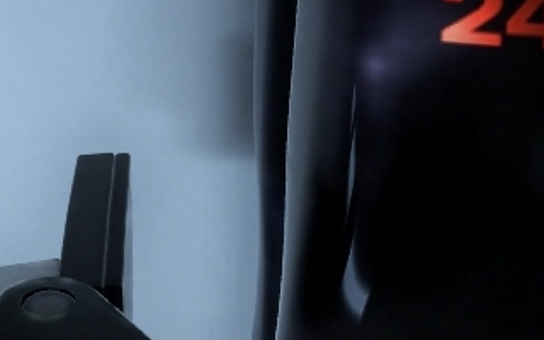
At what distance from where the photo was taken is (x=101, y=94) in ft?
0.602

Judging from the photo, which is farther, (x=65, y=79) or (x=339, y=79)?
(x=65, y=79)

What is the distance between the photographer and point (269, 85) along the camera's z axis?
166 mm

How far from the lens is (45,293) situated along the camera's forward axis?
0.374 feet

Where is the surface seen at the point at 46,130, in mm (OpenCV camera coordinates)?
(-36, -6, 185)

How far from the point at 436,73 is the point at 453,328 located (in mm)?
30

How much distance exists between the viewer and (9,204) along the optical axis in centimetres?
19.0

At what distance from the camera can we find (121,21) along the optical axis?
17.9 centimetres

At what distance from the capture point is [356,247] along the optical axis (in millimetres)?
137

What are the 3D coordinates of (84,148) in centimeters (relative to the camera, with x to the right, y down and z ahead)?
(-3.0, -0.3, 18.7)

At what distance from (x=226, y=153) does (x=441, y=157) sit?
0.062 m

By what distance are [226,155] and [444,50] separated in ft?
0.212

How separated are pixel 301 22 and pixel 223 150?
1.79 inches

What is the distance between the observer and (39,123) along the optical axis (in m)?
0.185

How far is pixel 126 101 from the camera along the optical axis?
0.605 ft

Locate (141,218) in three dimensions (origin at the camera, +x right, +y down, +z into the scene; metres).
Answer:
(-0.022, 0.008, 0.193)

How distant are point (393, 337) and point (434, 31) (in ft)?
0.119

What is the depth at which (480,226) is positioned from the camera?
13.6 centimetres

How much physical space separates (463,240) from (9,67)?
0.081 meters
